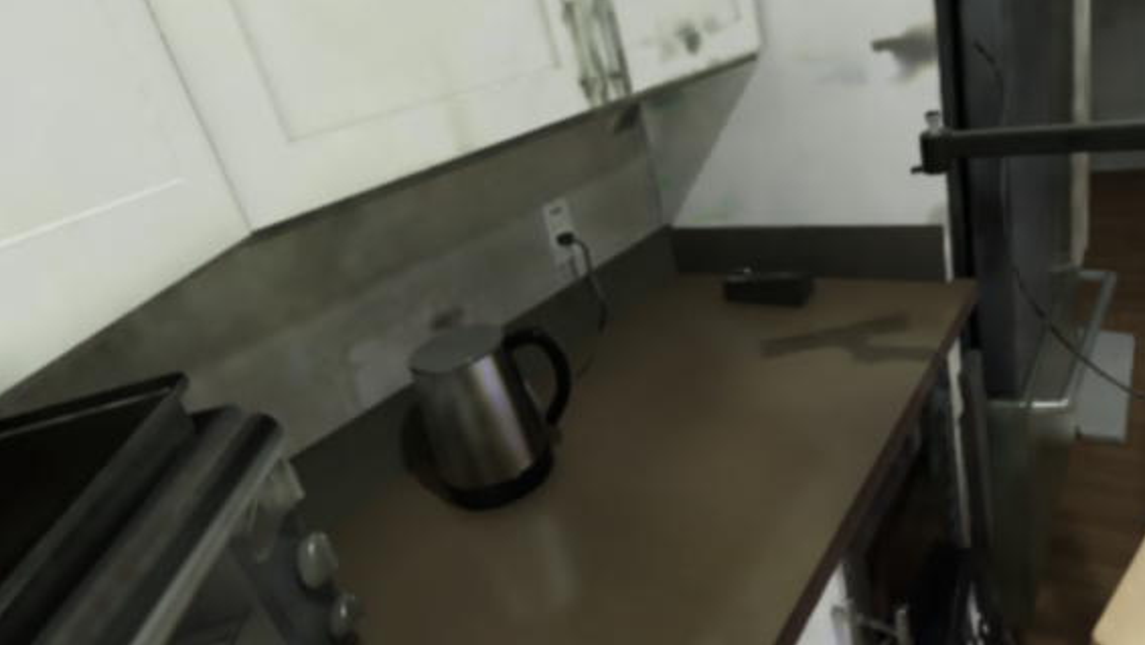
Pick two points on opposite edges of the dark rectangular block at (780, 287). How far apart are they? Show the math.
Real size ≈ 17.1 cm
Opposite edges: (723, 286), (814, 289)
Size in the image = √((814 − 723)² + (289 − 286)²) = 91 px
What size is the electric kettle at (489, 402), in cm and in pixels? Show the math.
Real size ≈ 19.2 cm
Opposite edges: (423, 421), (571, 379)
Size in the image = √((571 − 423)² + (421 − 379)²) = 154 px
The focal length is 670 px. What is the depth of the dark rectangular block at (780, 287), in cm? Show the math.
Depth = focal length × real size / size in the image = 670 × 17.1 / 91 = 125.9 cm
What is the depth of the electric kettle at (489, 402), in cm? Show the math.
Depth = focal length × real size / size in the image = 670 × 19.2 / 154 = 83.5 cm
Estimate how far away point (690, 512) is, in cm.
78.8
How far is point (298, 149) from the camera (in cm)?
57.9
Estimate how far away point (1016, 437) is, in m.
1.291
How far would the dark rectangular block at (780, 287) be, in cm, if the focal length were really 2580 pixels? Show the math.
Depth = focal length × real size / size in the image = 2580 × 17.1 / 91 = 484.8 cm
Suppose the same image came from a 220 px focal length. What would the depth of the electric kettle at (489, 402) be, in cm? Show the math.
Depth = focal length × real size / size in the image = 220 × 19.2 / 154 = 27.4 cm
